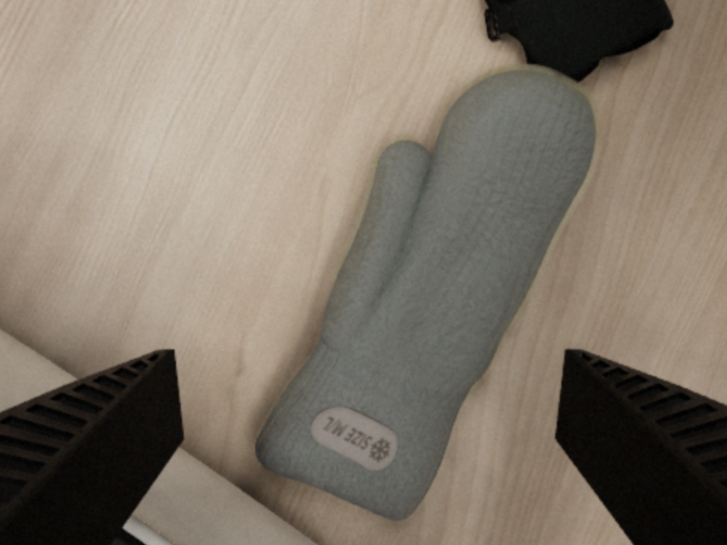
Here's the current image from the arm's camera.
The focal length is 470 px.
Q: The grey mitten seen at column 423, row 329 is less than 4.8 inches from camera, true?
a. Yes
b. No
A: b
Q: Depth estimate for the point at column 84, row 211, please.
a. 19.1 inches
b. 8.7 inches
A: b
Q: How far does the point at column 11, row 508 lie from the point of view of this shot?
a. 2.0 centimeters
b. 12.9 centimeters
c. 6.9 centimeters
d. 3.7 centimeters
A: c
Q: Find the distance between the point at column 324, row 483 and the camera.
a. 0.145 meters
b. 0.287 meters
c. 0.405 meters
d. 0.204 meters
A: d
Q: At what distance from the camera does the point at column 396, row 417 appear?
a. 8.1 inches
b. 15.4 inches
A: a
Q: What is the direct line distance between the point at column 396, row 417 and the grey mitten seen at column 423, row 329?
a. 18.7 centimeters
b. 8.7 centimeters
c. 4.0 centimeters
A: c
